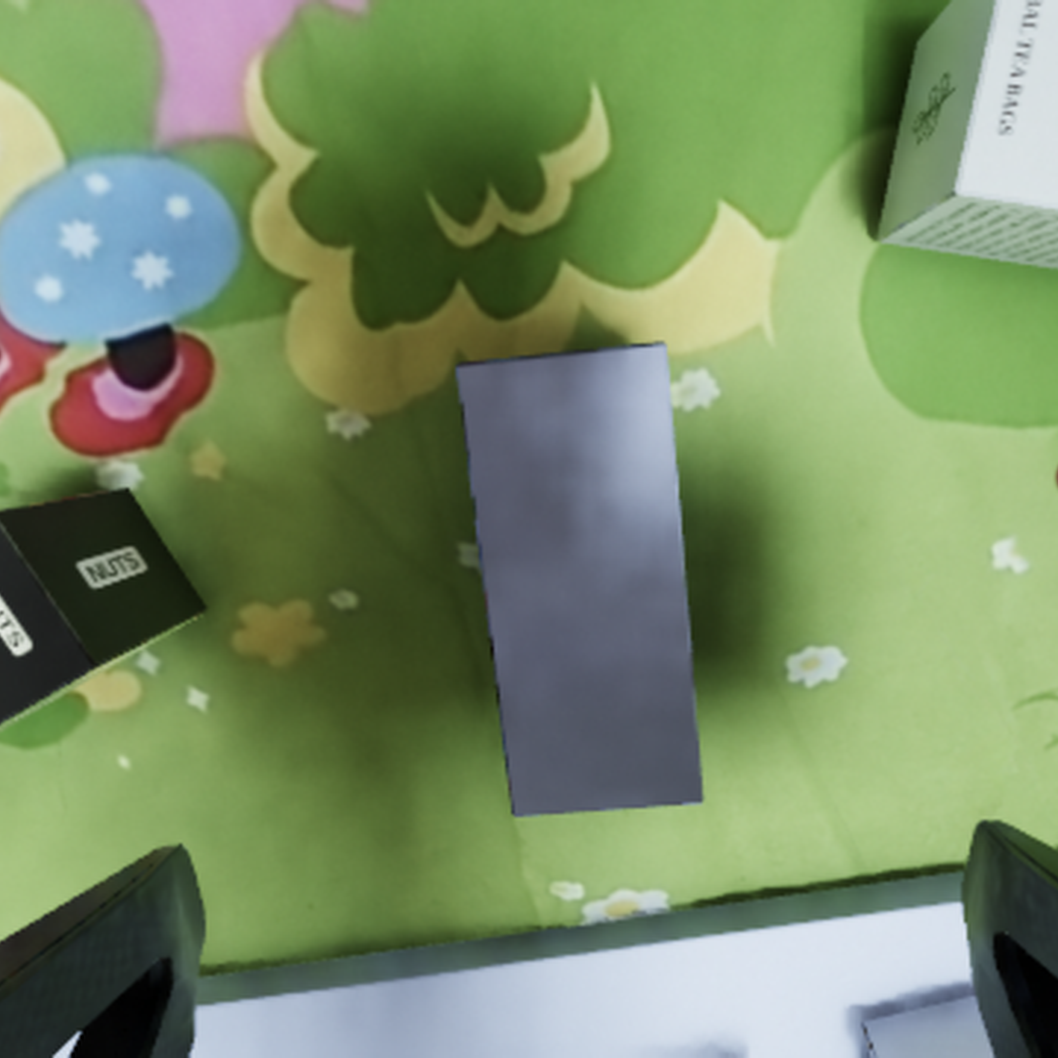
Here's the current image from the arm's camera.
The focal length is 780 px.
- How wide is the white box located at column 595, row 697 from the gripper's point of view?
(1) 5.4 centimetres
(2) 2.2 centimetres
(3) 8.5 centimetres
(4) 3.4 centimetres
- 4
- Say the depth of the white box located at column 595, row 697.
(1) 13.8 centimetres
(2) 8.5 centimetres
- 1
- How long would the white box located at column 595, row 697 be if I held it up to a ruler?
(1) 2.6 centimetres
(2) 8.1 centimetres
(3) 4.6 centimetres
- 2
